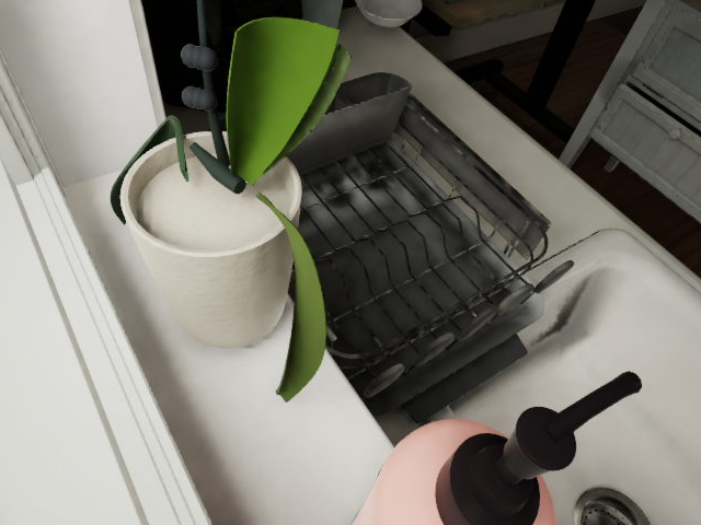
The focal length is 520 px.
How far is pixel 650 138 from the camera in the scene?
1573 mm

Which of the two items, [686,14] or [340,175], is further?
[686,14]

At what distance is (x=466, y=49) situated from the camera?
8.938 feet

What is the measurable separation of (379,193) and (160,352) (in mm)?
495

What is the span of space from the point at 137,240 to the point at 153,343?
0.101 metres

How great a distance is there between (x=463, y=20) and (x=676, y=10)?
620 mm

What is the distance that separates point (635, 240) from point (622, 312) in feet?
0.364

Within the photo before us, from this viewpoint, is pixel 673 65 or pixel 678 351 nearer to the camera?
pixel 678 351

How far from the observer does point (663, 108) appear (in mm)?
1847

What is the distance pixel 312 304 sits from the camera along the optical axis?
23.7 centimetres

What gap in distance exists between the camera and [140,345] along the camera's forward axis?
321 mm

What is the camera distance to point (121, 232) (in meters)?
0.371

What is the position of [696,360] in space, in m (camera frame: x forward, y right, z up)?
(0.718, 0.475, -0.135)

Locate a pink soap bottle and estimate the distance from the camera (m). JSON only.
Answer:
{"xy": [435, 466], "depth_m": 0.168}

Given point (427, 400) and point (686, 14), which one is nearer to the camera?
point (427, 400)

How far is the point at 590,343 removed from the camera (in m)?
0.856

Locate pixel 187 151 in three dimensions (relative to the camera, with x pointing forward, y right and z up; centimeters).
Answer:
(28.2, -8.8, 6.0)

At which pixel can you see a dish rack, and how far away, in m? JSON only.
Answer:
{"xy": [421, 131], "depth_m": 0.770}

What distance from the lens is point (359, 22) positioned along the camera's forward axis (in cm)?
109.0

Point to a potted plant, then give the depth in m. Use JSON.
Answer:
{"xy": [243, 185], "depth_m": 0.257}
